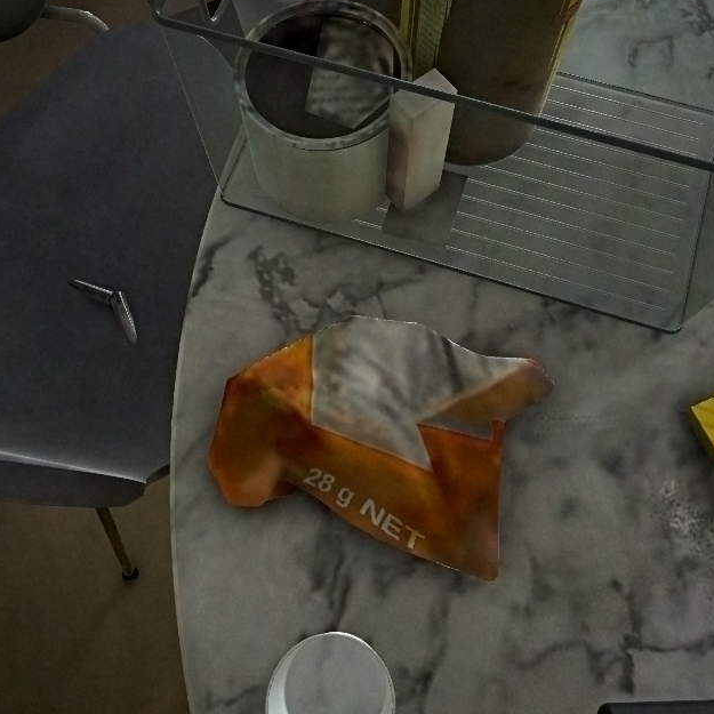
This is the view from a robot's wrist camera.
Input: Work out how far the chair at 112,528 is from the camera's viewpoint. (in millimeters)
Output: Roughly 907 mm.
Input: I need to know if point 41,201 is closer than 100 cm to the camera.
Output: yes
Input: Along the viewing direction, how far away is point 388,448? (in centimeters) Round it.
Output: The depth is 29 cm.
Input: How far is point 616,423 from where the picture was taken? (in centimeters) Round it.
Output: Its depth is about 33 cm.
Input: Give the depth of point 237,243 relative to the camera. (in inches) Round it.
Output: Depth: 14 in.
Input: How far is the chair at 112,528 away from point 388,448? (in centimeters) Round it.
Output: ~72 cm
